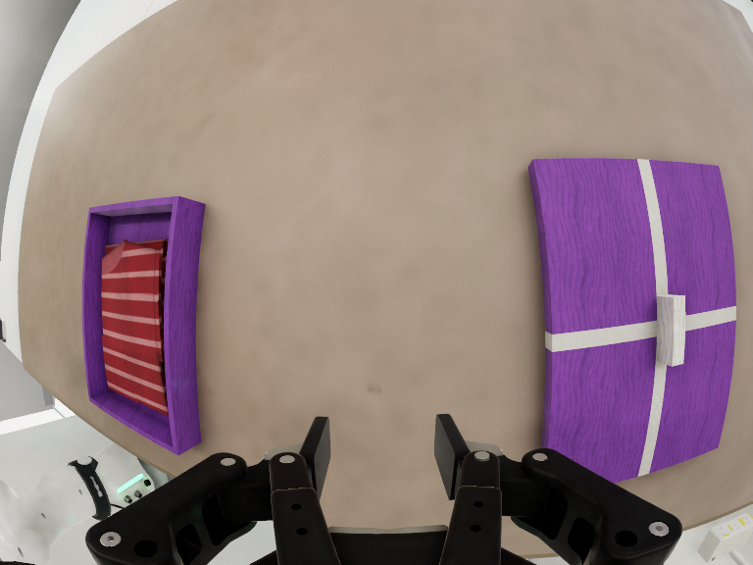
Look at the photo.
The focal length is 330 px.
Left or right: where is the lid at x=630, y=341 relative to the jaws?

I'd say right.

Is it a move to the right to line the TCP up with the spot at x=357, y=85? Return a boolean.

false

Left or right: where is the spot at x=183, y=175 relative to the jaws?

left

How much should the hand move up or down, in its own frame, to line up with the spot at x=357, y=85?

Move the gripper 26.2 cm up.

